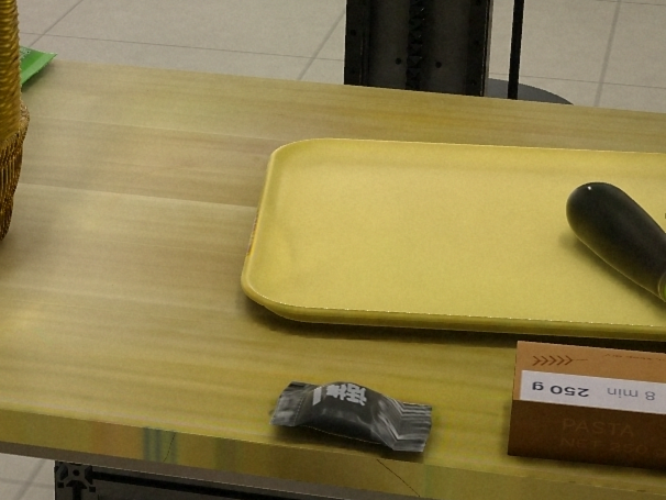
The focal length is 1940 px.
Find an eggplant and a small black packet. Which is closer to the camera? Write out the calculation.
Eggplant: at (639, 242), depth ~ 125.4 cm
Small black packet: at (339, 399), depth ~ 108.6 cm
Depths: 108.6 < 125.4
Closer to the camera: small black packet
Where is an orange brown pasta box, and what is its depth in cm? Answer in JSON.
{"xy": [605, 415], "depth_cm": 105.0}
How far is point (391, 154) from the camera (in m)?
1.466
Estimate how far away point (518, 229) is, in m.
1.354
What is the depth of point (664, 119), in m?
1.577
